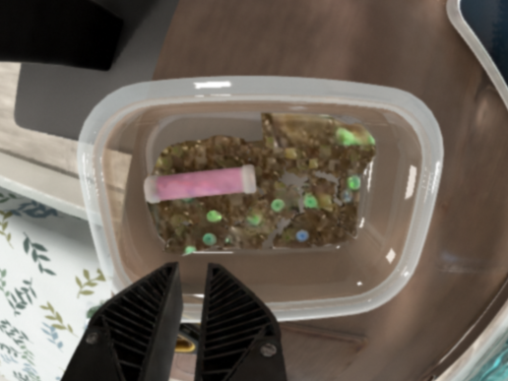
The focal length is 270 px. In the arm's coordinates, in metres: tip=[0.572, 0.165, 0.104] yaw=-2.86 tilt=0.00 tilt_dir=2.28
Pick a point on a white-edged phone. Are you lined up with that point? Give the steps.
White-edged phone: at (473, 18)
Going straight down, the gripper lands at: (214, 238)
Gap right in the image ~ 0.165 m
Gap up in the image ~ 0.153 m
Image right, in the arm's axes = (cos(yaw), sin(yaw)) = (cos(-2.86), sin(-2.86)) = (-0.961, -0.278)
Image up, in the arm's axes = (-sin(yaw), cos(yaw)) = (0.278, -0.961)
Move = gap right * image right + gap up * image up = 0.165 * (-0.961, -0.278) + 0.153 * (0.278, -0.961) = (-0.116, -0.193) m
Goal = tip + move = (0.572, 0.165) + (-0.116, -0.193) = (0.456, -0.028) m
Length of the move = sqrt((-0.116)**2 + (-0.193)**2) = 0.225 m
Lined up (within 0.02 m)? 0.225 >= 0.02, so no
